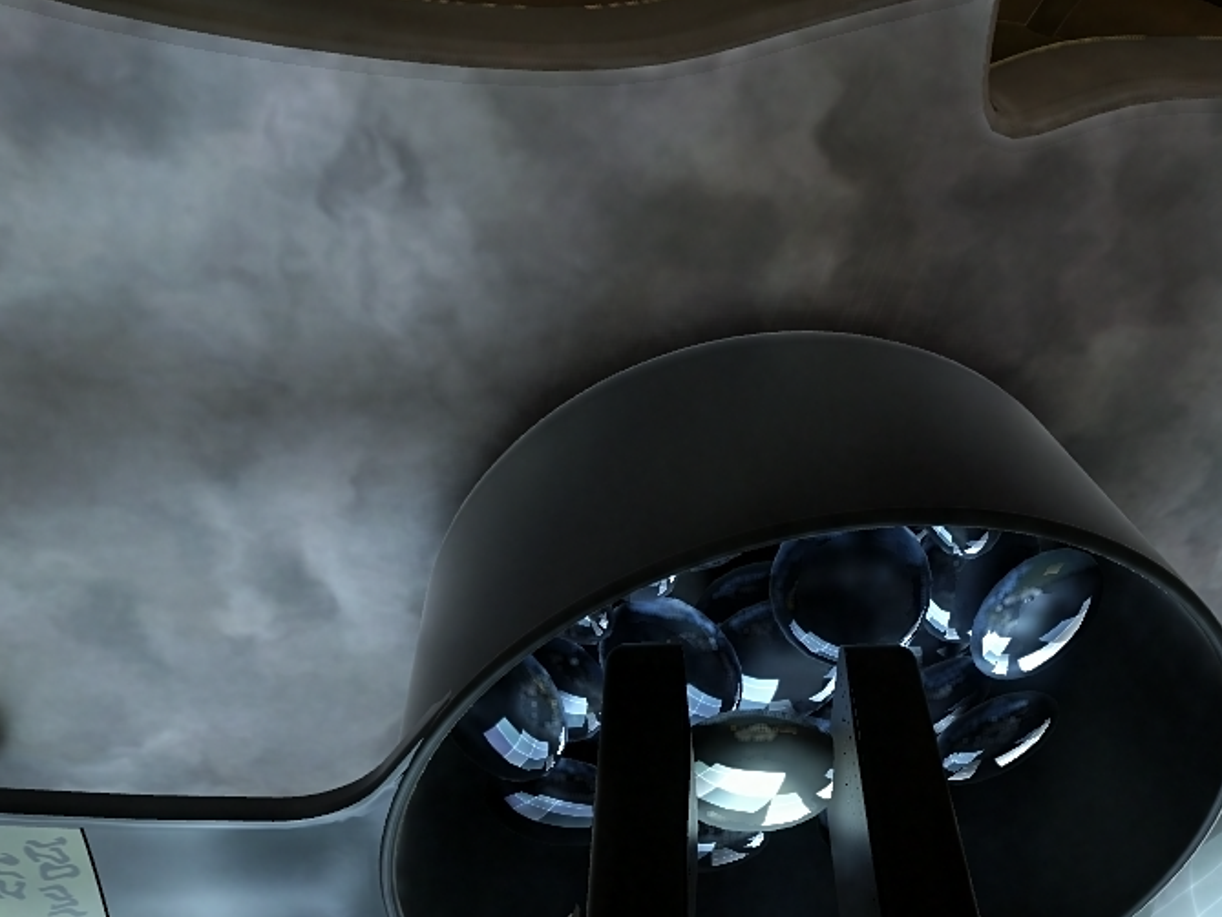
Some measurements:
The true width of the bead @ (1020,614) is 0.017 metres.
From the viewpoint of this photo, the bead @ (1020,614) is 0.130 metres away.
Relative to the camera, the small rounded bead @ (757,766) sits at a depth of 0.111 metres.
